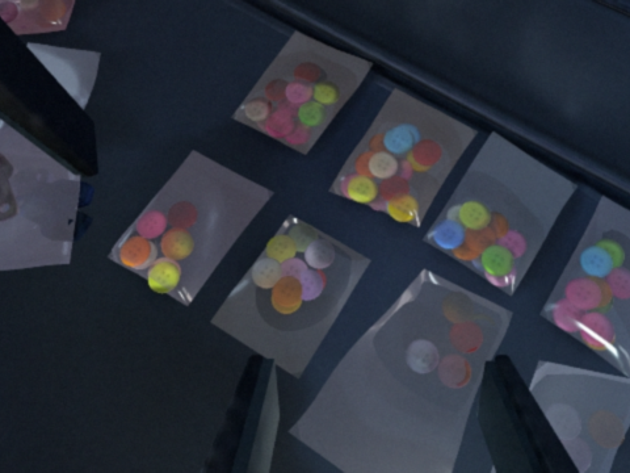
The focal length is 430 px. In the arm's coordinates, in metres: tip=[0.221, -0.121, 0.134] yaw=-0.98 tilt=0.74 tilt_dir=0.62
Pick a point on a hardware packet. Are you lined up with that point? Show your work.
Hardware packet: pixel (12, 229)
Where the gripper would land, going straight down: (372, 385)
Error right in the picture ≈ -0.110 m
Error up in the picture ≈ 0.045 m
Picture right, in the arm's axes = (cos(yaw), sin(yaw)) = (cos(-0.98), sin(-0.98)) = (0.557, -0.830)
Picture up, in the arm's axes = (-sin(yaw), cos(yaw)) = (0.830, 0.557)
Move = error right · picture right + error up · picture up = -0.110 · (0.557, -0.830) + 0.045 · (0.830, 0.557) = (-0.024, 0.116) m
Goal = tip + move = (0.221, -0.121) + (-0.024, 0.116) = (0.197, -0.005) m
Distance to move = √((-0.024)² + 0.116²) = 0.118 m
Lined up (within 0.02 m)? 0.118 ≥ 0.02, so no
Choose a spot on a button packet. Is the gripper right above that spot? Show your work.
Button packet: pixel (484, 227)
Where the gripper would land, going straight down: (372, 385)
Error right in the picture ≈ 0.055 m
Error up in the picture ≈ 0.071 m
Picture right, in the arm's axes = (cos(yaw), sin(yaw)) = (cos(-0.98), sin(-0.98)) = (0.557, -0.830)
Picture up, in the arm's axes = (-sin(yaw), cos(yaw)) = (0.830, 0.557)
Move = error right · picture right + error up · picture up = 0.055 · (0.557, -0.830) + 0.071 · (0.830, 0.557) = (0.090, -0.006) m
Goal = tip + move = (0.221, -0.121) + (0.090, -0.006) = (0.311, -0.127) m
Distance to move = √(0.090² + (-0.006)²) = 0.090 m
Lined up (within 0.02 m)? 0.090 ≥ 0.02, so no
